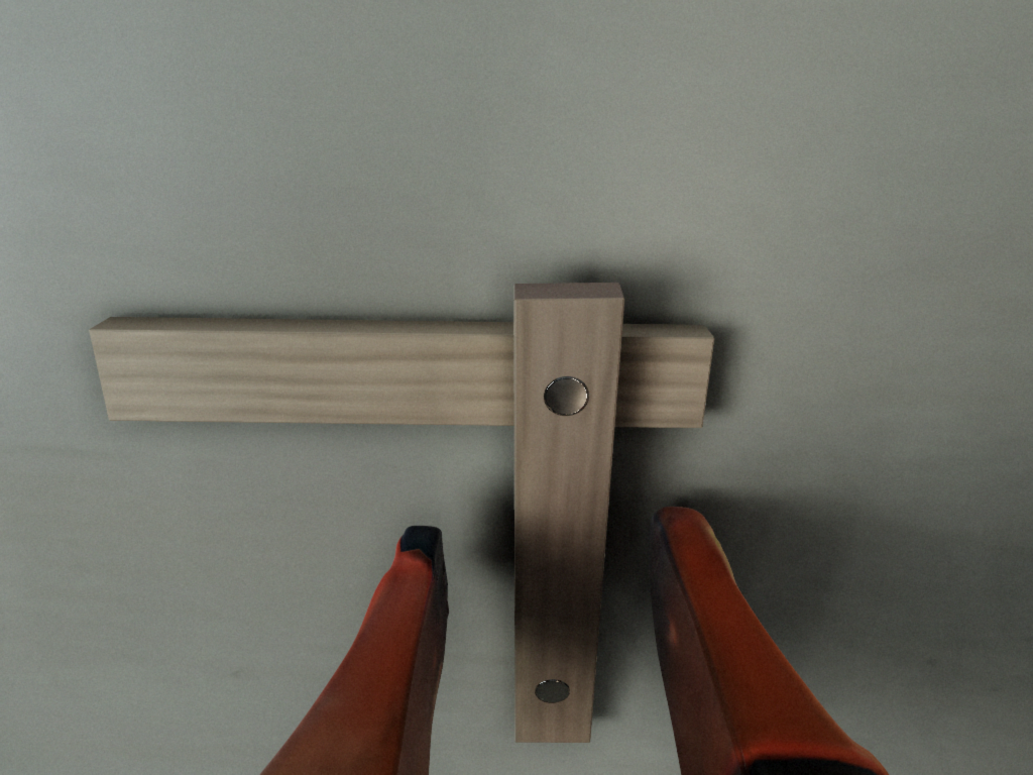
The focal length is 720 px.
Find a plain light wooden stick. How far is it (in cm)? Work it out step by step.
Location: (472, 374)
Endpoints: (301, 422), (302, 318)
Size in the image = √((302 - 301)² + (422 - 318)²) = 104 px
Actual size ≈ 1.9 cm
Distance = focal length × actual size / size in the image = 720 × 1.9 / 104 = 13.2 cm
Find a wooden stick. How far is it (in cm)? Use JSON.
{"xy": [575, 371], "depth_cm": 11.8}
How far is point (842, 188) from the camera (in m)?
0.122
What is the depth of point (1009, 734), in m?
0.173
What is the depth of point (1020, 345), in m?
0.133
